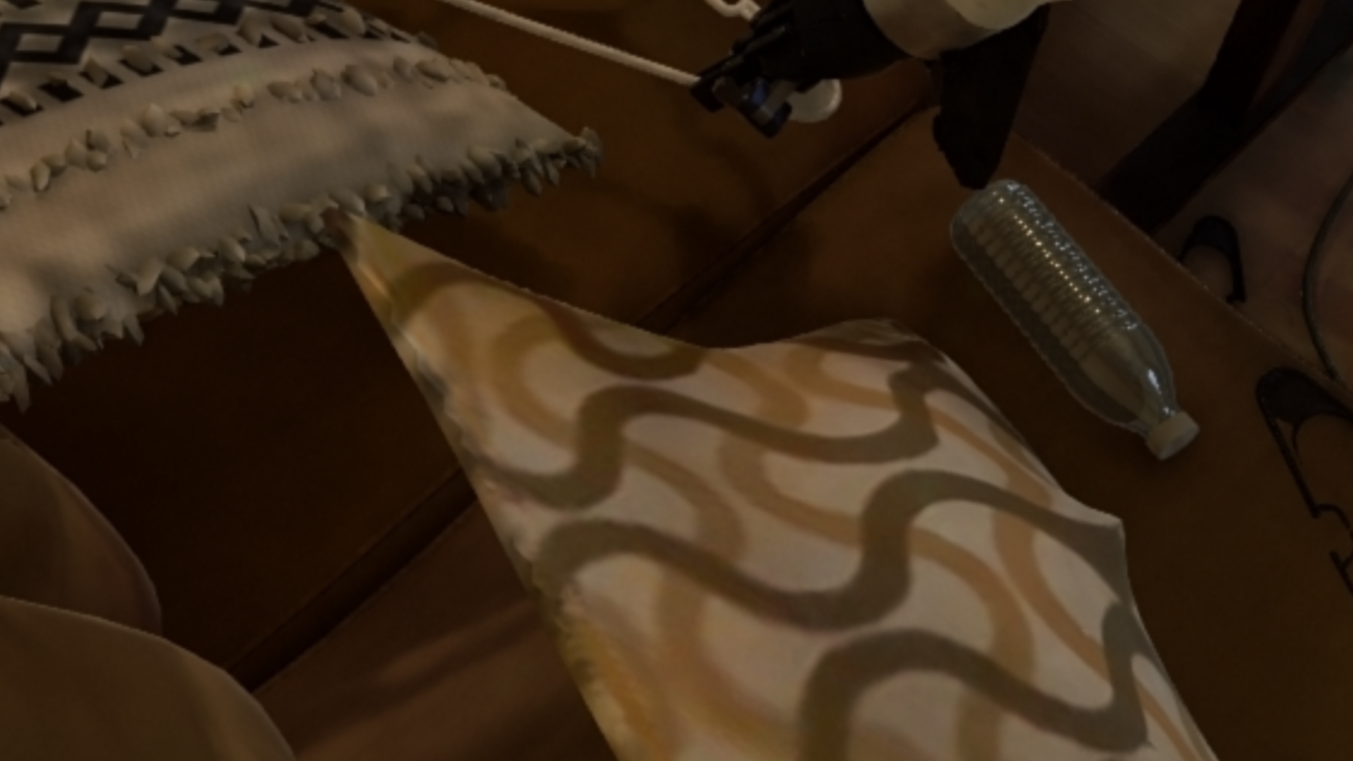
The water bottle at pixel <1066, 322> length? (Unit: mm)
202 mm

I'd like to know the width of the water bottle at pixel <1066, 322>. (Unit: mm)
59 mm

